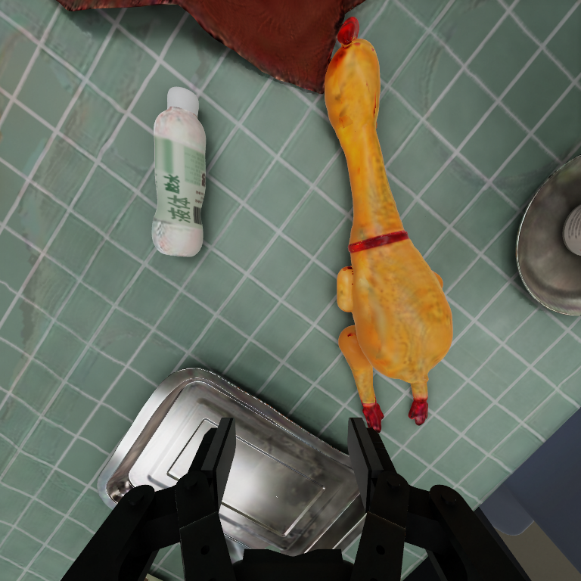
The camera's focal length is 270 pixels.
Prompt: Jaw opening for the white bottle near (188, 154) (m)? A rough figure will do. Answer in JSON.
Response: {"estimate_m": 0.04}

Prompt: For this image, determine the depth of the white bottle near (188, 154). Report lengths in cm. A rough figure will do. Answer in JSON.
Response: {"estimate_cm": 19}

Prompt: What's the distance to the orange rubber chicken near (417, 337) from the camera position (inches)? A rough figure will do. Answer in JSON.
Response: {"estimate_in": 7}

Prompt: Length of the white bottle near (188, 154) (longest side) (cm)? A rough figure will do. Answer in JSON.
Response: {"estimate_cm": 10}

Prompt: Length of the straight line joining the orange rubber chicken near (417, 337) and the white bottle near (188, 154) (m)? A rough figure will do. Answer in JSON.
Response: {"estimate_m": 0.21}

